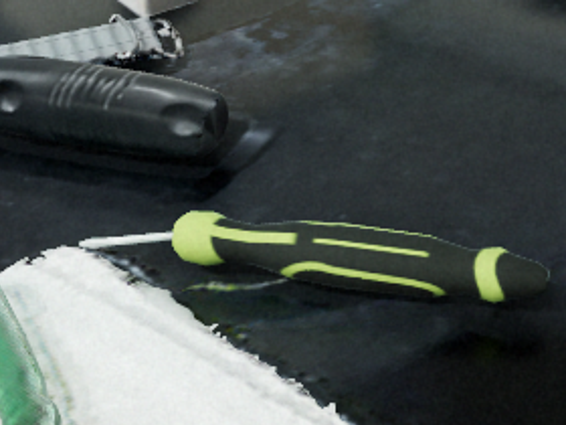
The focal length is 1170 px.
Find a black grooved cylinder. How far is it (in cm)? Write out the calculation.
Pixel: (17, 83)
Opposite edges: (88, 147), (101, 65)
Apparent span = √((101 − 88)² + (147 − 65)²) = 83 px
Physical span ≈ 2.4 cm
Depth = focal length × physical span ÷ apparent span = 1170 × 2.4 ÷ 83 = 33.8 cm
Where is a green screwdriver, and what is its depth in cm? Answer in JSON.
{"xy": [9, 381], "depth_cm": 23.5}
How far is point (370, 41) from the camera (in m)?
0.380
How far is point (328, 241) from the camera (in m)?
0.269
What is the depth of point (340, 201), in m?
0.309
